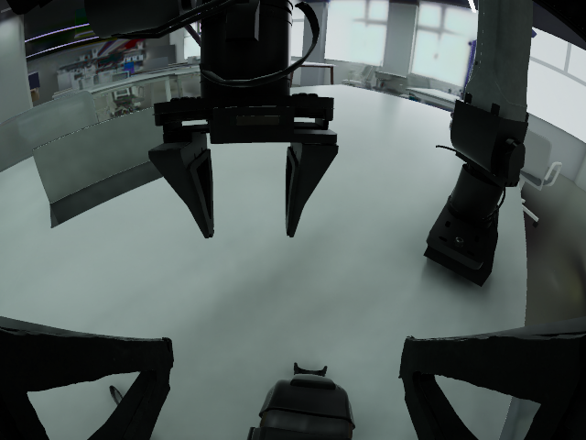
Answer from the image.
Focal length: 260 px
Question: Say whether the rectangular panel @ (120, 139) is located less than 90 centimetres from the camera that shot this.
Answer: Yes

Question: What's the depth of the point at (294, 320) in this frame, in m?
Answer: 0.223 metres

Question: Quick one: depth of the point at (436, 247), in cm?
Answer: 25.0 centimetres

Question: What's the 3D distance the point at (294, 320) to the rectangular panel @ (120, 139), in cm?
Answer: 47.2 centimetres

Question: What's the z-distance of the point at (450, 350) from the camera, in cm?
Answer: 4.8 centimetres

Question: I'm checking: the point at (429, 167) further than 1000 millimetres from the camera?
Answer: No

